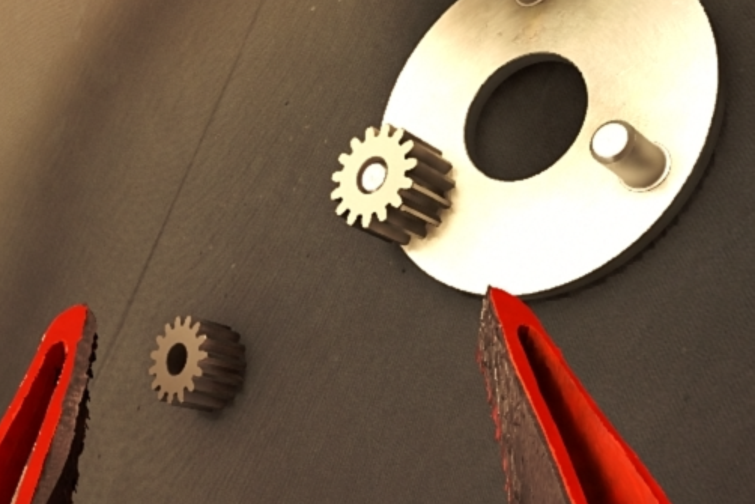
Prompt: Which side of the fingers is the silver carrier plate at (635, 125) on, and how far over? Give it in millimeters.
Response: Right: 118 mm

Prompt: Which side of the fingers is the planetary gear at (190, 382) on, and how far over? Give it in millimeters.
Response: Left: 41 mm

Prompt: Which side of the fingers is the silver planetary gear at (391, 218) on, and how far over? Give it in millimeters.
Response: Right: 41 mm

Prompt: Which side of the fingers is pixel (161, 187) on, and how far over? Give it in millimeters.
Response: Left: 68 mm

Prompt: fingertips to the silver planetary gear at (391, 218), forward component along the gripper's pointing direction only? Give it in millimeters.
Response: 140 mm

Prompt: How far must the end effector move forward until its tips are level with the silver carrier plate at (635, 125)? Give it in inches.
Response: 5.1 in

